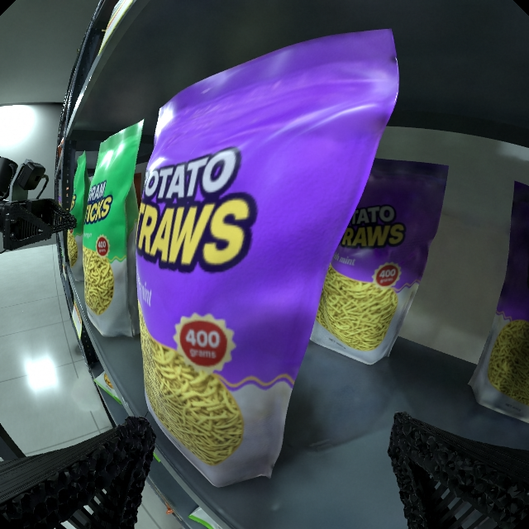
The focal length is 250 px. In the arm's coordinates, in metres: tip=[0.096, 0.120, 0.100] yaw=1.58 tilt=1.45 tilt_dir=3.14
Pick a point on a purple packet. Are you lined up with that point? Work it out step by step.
Purple packet: at (211, 269)
Spot straight below the gripper: (252, 522)
Error right in the picture: about -0.028 m
Error up in the picture: about 0.038 m
Picture right, in the arm's axes = (cos(yaw), sin(yaw)) = (cos(1.58), sin(1.58)) = (-0.009, 1.000)
Picture up, in the arm's axes = (-sin(yaw), cos(yaw)) = (-1.000, -0.009)
Move = error right * picture right + error up * picture up = -0.028 * (-0.009, 1.000) + 0.038 * (-1.000, -0.009) = (-0.038, -0.028) m
Goal = tip + move = (0.096, 0.120) + (-0.038, -0.028) = (0.058, 0.092) m
Distance to move = sqrt((-0.038)^2 + (-0.028)^2) = 0.047 m
Lined up (within 0.02 m)? 0.047 >= 0.02, so no
